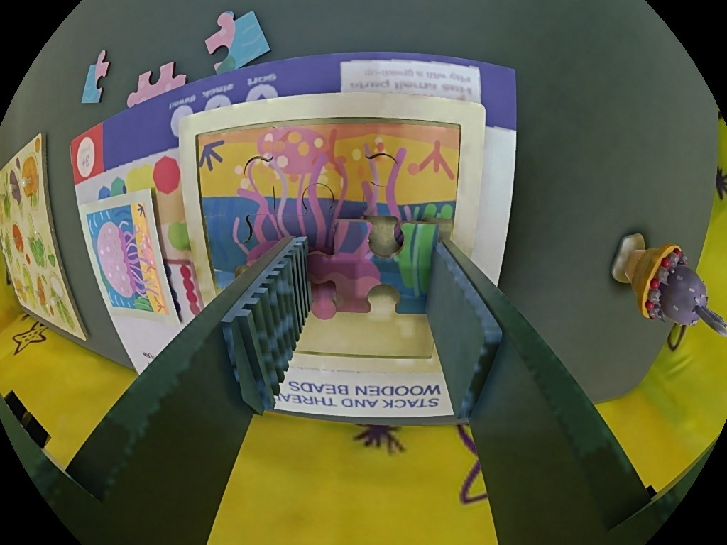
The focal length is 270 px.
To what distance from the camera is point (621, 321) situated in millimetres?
147

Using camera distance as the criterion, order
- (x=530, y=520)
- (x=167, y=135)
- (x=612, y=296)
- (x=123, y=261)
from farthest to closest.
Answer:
(x=612, y=296) → (x=123, y=261) → (x=167, y=135) → (x=530, y=520)

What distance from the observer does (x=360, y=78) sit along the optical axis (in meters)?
0.071

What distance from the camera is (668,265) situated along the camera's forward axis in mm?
82

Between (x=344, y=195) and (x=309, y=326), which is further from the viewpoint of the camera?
(x=309, y=326)

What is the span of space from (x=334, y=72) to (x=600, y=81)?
0.504 feet

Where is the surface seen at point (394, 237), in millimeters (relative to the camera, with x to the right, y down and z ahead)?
(10, -12, 89)

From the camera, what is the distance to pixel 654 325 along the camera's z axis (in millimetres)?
149

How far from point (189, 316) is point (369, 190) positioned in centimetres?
10.4

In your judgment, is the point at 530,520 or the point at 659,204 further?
the point at 659,204

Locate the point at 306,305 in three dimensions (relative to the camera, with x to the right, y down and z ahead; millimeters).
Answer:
(-18, 10, 81)

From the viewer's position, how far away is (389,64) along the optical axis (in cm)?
6.9

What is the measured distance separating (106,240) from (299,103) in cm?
12.3

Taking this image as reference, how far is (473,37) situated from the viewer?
0.087m

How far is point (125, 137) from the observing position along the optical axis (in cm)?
7.7

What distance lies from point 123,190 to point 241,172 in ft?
0.234

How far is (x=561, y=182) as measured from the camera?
0.113 m
